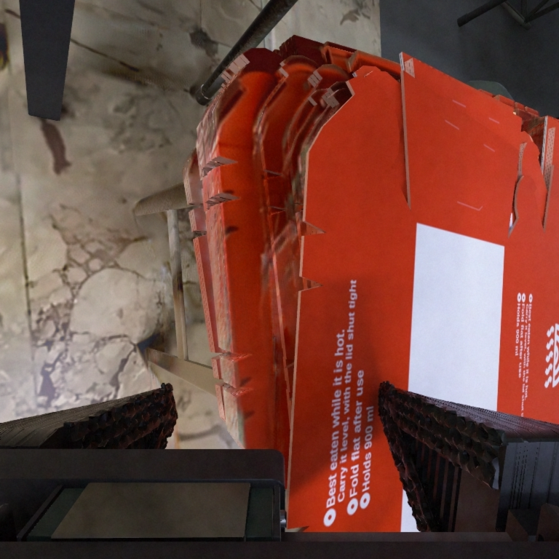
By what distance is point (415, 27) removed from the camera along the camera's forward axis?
110.7 cm

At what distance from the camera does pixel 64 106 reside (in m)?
0.565

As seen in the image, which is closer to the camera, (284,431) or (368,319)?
(368,319)

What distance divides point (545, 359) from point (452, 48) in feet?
4.531

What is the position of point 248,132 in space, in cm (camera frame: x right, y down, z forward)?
(-1.8, -8.7, 20.2)

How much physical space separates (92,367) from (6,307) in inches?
6.40

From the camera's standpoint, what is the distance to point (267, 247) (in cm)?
20.8

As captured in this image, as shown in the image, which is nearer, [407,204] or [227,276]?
[407,204]

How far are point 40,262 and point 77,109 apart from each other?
0.874 feet

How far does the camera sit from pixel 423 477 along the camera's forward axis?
11.6 centimetres

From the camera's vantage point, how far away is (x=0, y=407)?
525 millimetres

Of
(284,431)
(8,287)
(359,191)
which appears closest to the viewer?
(359,191)

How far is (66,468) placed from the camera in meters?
0.064

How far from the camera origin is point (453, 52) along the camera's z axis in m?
1.239

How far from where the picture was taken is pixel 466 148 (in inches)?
7.74

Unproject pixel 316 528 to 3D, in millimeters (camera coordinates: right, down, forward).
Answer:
(15, 99, 134)

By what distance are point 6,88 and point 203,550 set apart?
0.710 metres
